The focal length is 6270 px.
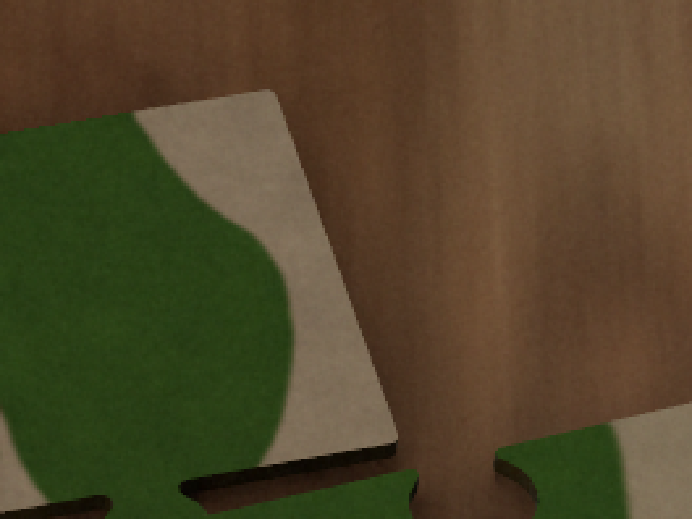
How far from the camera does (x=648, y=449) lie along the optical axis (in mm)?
677

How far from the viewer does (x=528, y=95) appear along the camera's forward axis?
0.713 metres

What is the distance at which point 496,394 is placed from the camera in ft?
2.248

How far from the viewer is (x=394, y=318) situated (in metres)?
0.691

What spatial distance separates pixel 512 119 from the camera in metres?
0.710

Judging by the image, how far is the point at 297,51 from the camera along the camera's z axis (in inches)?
28.14

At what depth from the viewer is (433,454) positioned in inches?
26.75

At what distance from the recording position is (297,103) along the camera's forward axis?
71.0 centimetres

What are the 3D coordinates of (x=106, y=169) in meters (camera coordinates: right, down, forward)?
(-0.027, -0.010, 0.698)

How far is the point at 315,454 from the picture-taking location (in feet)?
2.212

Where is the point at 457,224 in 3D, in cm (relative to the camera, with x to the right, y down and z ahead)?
(1.2, -0.4, 70.0)

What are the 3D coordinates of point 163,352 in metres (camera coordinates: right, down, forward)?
(-0.020, 0.010, 0.682)
